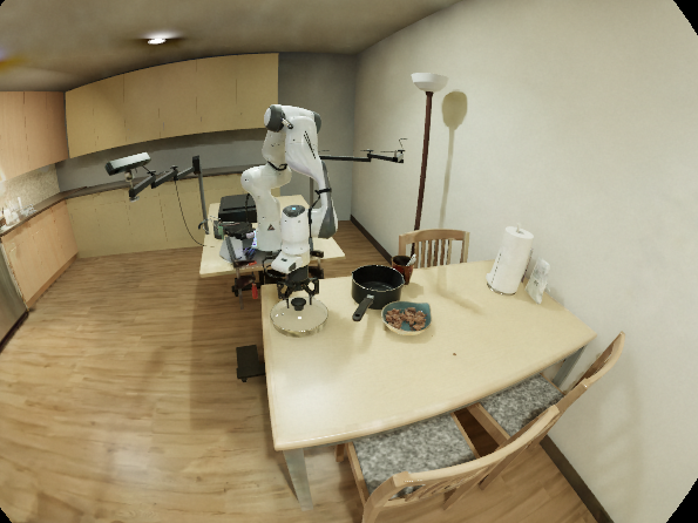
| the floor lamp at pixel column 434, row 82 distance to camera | 151.6cm |
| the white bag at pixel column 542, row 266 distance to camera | 110.2cm |
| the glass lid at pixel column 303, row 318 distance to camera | 95.4cm |
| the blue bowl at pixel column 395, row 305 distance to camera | 108.4cm |
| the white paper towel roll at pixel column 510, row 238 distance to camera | 111.5cm |
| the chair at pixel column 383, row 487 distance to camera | 50.1cm |
